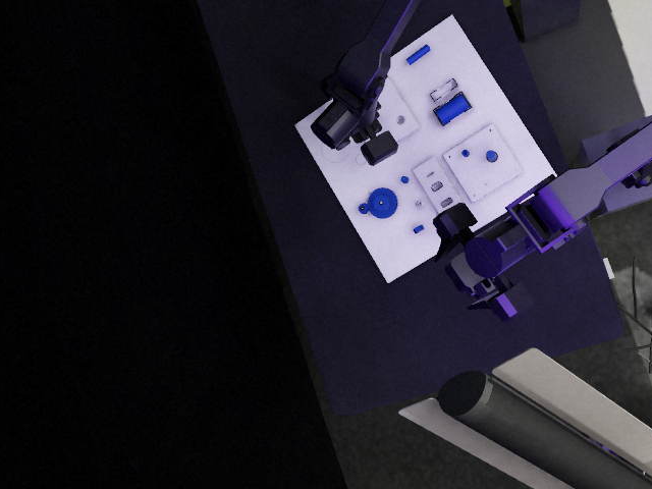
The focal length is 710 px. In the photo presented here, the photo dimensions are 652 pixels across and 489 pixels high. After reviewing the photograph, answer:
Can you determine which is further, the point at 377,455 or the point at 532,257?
the point at 377,455

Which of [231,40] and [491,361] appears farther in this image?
[231,40]

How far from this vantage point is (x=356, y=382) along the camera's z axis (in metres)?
1.45

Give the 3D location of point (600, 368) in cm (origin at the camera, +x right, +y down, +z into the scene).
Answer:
(81.7, 36.8, 211.2)

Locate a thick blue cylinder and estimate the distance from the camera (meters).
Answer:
(462, 104), 1.345 meters

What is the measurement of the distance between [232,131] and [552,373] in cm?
205.9

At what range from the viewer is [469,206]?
137.3cm

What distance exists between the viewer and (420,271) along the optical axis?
140.9 cm

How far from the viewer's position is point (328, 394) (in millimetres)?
1468

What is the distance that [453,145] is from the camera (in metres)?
1.38

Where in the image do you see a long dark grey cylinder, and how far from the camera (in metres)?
[509, 435], 0.547 metres

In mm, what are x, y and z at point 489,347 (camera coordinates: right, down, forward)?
(316, 200, 1369)

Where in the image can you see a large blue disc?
(377,208)

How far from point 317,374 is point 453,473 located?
538mm

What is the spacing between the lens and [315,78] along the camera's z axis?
147.3 cm

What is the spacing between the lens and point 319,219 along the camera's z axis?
1.47 metres

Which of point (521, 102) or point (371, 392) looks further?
point (371, 392)

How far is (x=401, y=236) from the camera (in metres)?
1.41

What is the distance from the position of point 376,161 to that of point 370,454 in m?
1.34

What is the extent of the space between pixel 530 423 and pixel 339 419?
1863 millimetres
